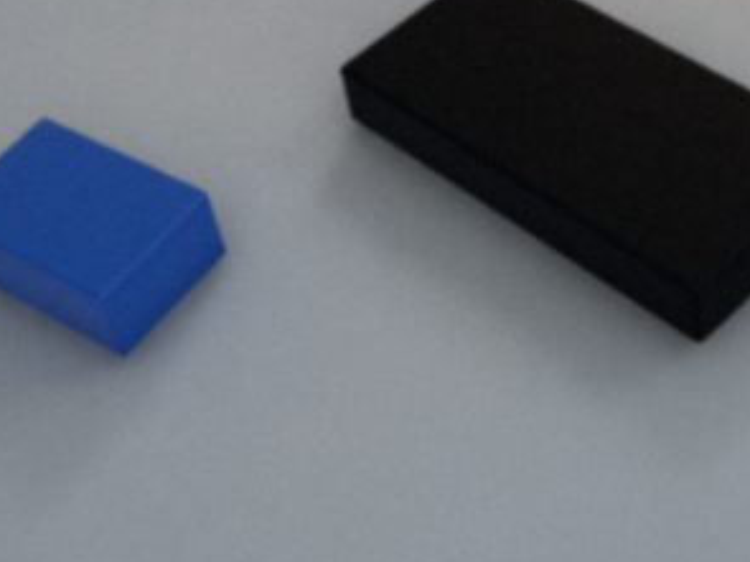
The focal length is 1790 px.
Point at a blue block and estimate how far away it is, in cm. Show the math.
Position in the image: (141, 225)
Endpoints: (38, 312), (124, 155)
Size in pixels = √((124 − 38)² + (312 − 155)²) = 179 px
Real size ≈ 6.7 cm
Distance = focal length × real size / size in pixels = 1790 × 6.7 / 179 = 67.0 cm
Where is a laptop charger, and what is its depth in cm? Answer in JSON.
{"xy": [738, 171], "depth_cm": 64.1}
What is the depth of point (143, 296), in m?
0.66
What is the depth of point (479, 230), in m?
0.68
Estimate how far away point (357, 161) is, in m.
0.72
